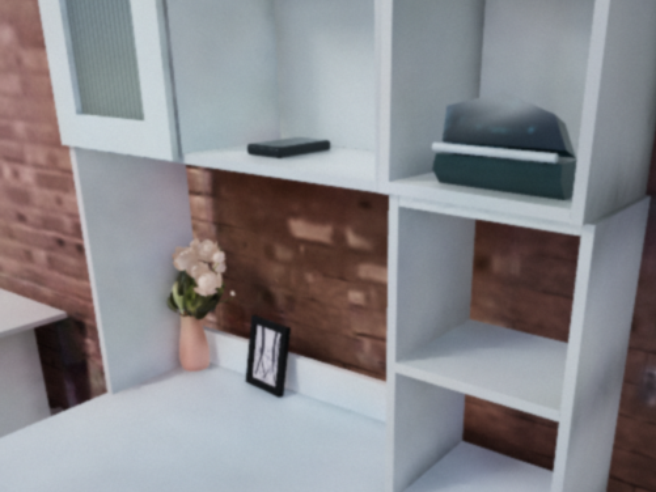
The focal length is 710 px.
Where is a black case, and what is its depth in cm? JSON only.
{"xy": [266, 149], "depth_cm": 112.2}
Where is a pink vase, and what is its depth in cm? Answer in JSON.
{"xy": [194, 361], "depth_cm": 158.2}
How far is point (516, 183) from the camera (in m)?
0.876
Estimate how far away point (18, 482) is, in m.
1.185
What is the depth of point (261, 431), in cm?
136.0
